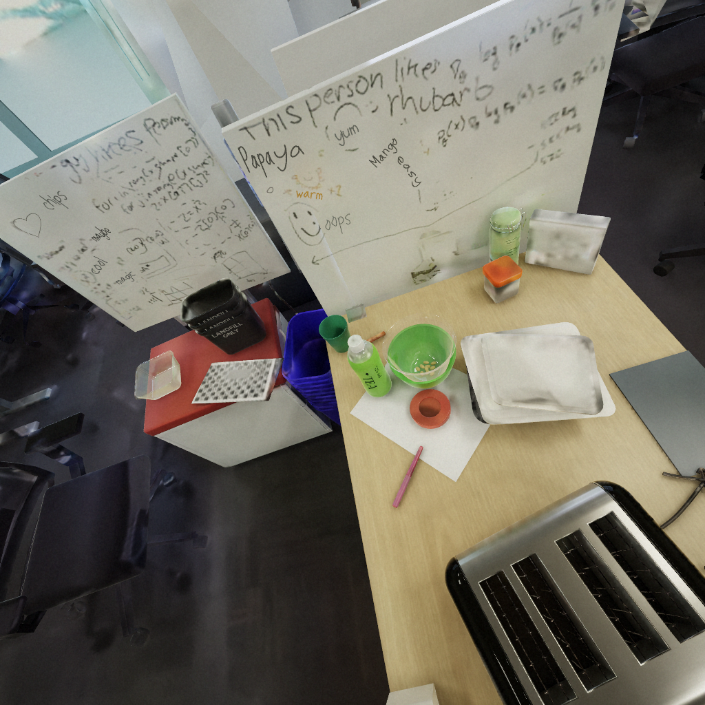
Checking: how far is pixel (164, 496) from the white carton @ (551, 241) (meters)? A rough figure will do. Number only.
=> 2.0
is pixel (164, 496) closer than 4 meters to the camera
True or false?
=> True
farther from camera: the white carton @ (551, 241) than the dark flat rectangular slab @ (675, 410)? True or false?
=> True
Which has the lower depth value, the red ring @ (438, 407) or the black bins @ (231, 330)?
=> red ring
